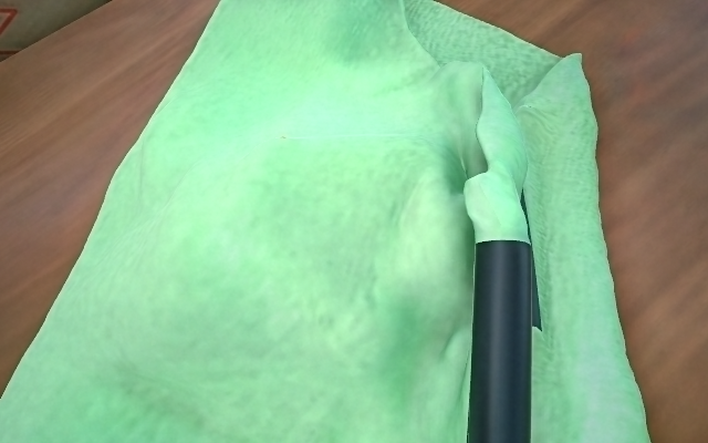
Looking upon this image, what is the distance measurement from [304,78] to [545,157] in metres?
0.083

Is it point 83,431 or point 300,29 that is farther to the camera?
point 300,29

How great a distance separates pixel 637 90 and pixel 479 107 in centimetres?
6.2

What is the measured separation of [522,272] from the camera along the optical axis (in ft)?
0.204

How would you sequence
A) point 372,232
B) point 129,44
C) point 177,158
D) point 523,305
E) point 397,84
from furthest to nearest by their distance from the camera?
1. point 129,44
2. point 397,84
3. point 177,158
4. point 372,232
5. point 523,305

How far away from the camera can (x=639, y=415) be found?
0.073 metres

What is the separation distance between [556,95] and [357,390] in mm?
97

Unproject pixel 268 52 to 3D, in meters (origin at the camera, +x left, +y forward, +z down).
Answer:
(0.031, 0.141, -0.062)

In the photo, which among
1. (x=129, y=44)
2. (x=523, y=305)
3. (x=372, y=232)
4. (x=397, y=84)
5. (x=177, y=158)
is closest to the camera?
(x=523, y=305)

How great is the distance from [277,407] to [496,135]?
0.249 ft

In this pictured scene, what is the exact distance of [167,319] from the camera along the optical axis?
7.7 cm

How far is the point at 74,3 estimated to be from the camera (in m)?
0.208

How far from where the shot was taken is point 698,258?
0.094 m

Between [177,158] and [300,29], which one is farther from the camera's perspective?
[300,29]

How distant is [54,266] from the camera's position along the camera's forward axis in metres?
0.129

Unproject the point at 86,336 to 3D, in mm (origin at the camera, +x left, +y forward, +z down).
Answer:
(63, 91, 27)

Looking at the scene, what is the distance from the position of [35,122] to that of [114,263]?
12.1 centimetres

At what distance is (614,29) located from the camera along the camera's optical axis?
0.135 metres

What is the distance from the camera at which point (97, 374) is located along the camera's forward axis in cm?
9.1

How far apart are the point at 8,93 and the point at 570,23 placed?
24.7 cm

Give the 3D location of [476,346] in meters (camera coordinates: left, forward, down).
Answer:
(-0.020, 0.063, 0.020)

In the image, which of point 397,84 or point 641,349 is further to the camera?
point 397,84

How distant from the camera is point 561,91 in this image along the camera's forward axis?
112mm
